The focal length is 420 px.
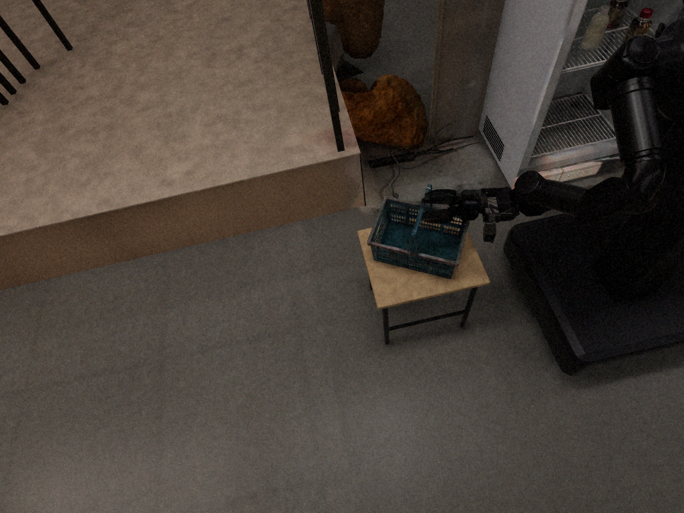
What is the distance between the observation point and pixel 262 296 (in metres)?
1.94

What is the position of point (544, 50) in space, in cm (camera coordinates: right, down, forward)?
(73.1, -74.6, 153.8)

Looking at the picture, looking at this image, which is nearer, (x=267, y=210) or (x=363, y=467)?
(x=363, y=467)

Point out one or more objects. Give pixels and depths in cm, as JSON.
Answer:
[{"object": "blue basket", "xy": [400, 240], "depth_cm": 150.9}, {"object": "bottle", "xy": [592, 43], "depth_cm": 160.0}, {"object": "small wooden-topped furniture", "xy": [402, 284], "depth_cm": 142.0}]

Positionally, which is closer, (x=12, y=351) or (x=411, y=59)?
(x=12, y=351)

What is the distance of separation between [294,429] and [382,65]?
2.23m

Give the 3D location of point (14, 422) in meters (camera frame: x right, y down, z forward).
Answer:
(-1.357, 0.688, 1.760)

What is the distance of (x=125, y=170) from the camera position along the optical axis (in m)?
1.94

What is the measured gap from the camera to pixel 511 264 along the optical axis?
5.722 ft

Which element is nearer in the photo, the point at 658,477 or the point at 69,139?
the point at 658,477

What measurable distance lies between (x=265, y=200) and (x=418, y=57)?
152.1 centimetres

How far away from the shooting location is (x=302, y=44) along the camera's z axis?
230.1 centimetres

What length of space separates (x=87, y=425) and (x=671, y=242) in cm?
213.8

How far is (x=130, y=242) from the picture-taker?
202.4 cm

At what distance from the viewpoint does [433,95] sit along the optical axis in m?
2.03

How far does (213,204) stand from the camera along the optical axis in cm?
192.1

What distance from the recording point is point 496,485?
1.45m

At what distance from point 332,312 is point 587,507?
1.12 metres
